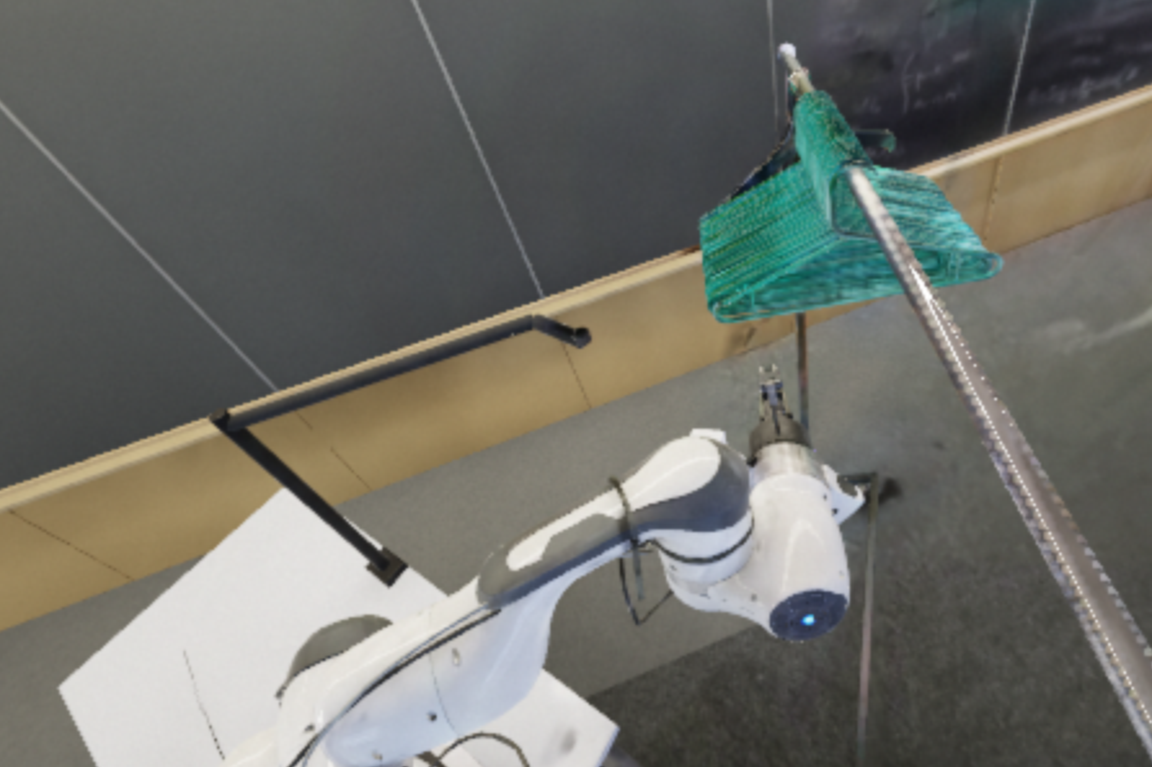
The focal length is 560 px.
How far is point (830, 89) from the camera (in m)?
2.046
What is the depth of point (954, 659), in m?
1.621
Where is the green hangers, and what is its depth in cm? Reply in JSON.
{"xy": [752, 244], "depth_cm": 89.1}
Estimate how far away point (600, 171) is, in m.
1.971
